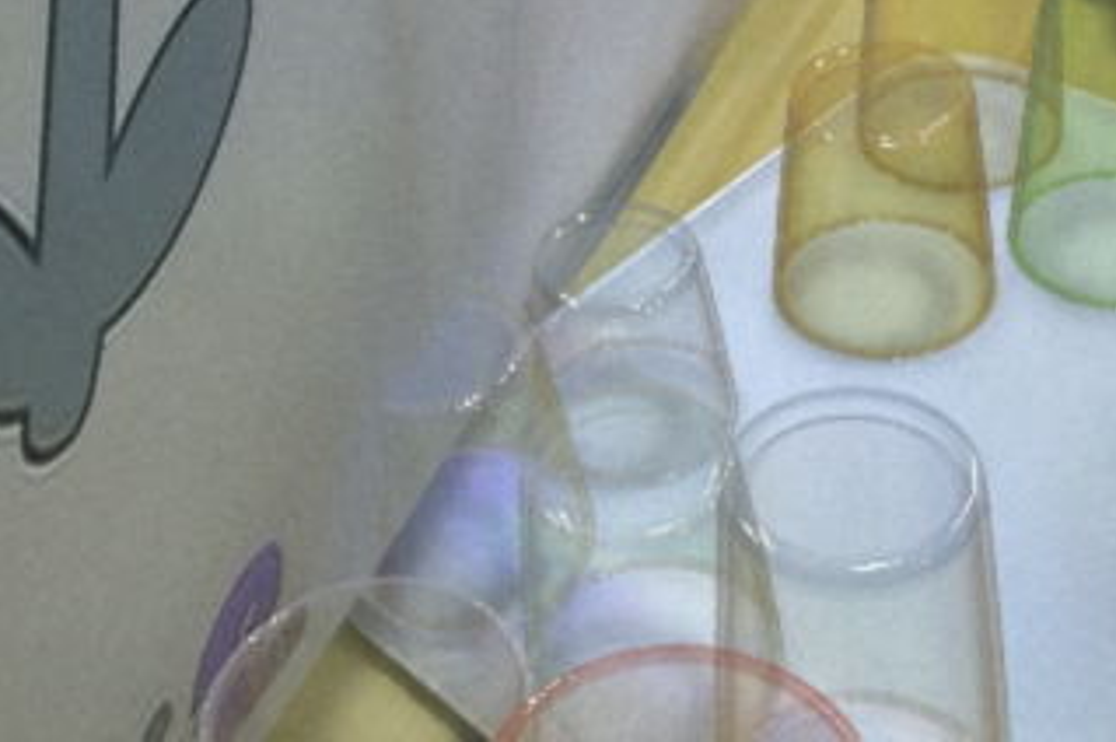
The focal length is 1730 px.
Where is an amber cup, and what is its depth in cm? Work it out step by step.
Pixel: (862, 131)
Endpoints: (885, 39), (885, 360)
Size in pixels = 360 - 39 = 321 px
Real size: about 11.4 cm
Distance from the camera = focal length * real size / size in pixels = 1730 * 11.4 / 321 = 61.4 cm
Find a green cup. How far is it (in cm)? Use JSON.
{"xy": [1086, 225], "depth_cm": 60.6}
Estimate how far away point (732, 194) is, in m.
0.700
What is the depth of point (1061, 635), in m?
0.517
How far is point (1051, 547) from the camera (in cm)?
54.4
